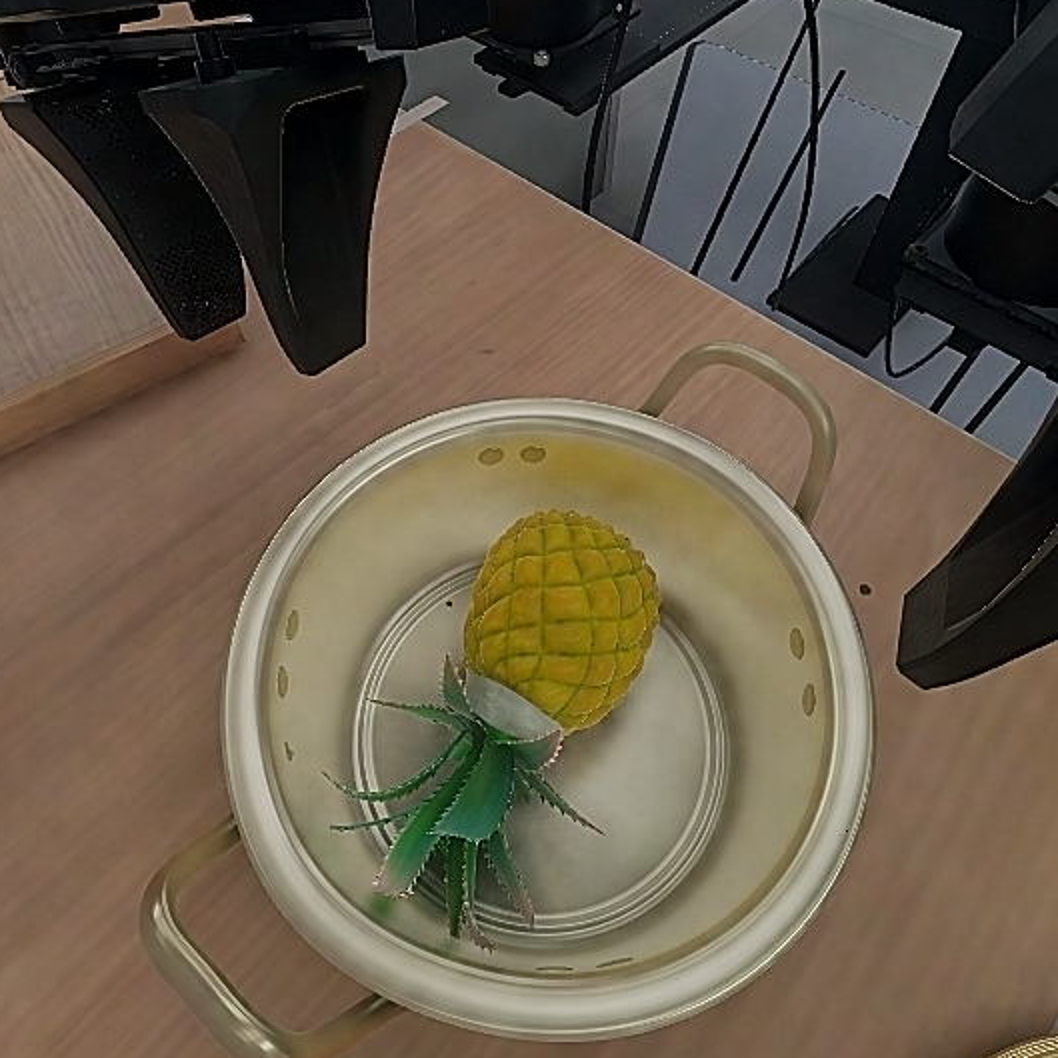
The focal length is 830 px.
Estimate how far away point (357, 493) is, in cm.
24.7
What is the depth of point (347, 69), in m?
0.166
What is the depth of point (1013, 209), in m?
0.332
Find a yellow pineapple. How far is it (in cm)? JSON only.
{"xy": [517, 707], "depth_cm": 23.1}
